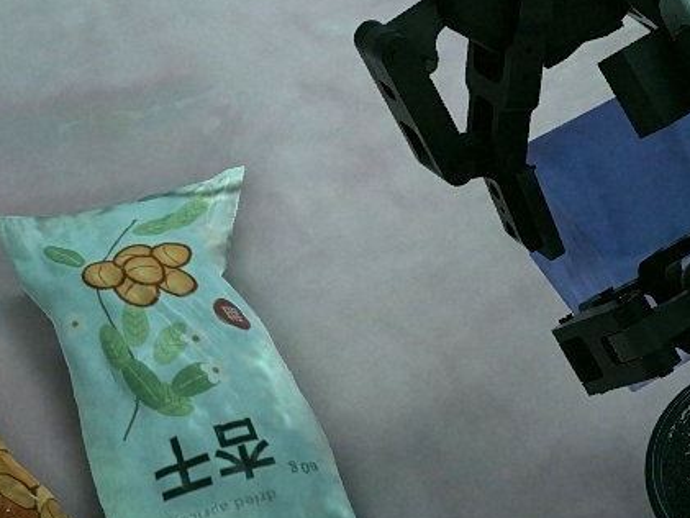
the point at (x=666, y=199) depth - 872 mm
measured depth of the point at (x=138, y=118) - 1161 mm
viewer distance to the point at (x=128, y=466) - 1029 mm
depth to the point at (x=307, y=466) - 1035 mm
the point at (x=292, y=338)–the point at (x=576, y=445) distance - 130 mm
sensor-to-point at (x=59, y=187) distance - 1146 mm
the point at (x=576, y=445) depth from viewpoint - 1051 mm
